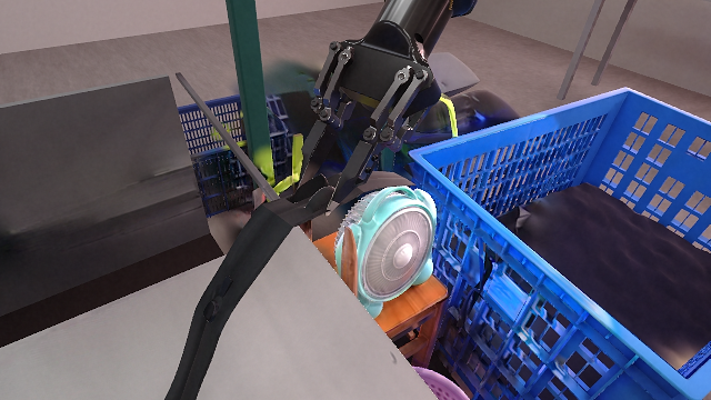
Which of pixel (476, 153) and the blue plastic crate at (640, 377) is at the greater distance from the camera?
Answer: pixel (476, 153)
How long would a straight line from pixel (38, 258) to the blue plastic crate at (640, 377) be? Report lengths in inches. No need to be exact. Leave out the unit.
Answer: 48
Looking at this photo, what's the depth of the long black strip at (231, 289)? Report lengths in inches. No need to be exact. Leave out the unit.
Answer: 10
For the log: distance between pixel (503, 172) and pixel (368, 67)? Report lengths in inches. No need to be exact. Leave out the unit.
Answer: 39
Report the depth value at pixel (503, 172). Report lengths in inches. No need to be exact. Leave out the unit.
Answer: 47
